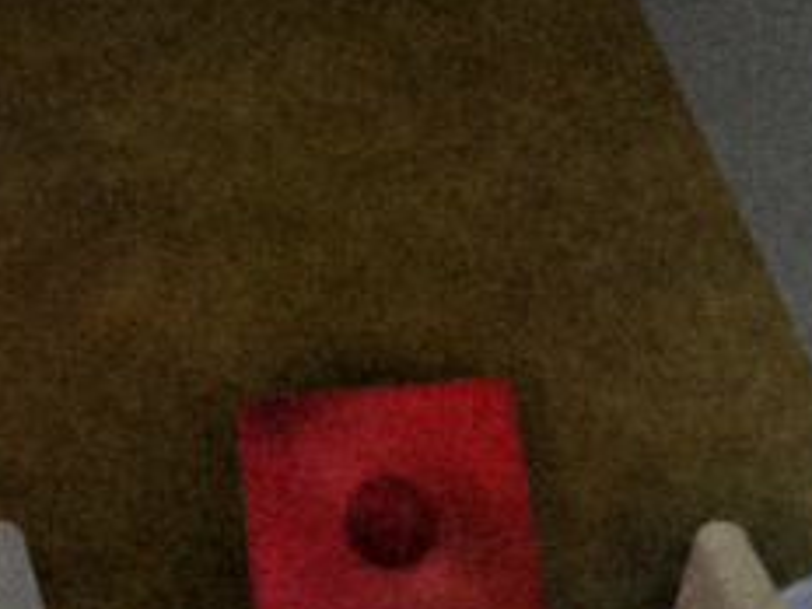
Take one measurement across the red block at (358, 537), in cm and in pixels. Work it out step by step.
Real size ≈ 3.4 cm
Endpoints: (248, 547), (535, 521)
Size in pixels = √((535 − 248)² + (547 − 521)²) = 288 px
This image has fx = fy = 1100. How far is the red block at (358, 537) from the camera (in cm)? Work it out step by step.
Distance from the camera = focal length × real size / size in pixels = 1100 × 3.4 / 288 = 13.0 cm
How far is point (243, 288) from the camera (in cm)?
17.3
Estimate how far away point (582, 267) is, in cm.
17.6
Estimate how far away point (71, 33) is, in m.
0.183
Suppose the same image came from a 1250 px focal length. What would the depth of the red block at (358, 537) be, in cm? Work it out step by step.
Distance from the camera = focal length × real size / size in pixels = 1250 × 3.4 / 288 = 14.8 cm
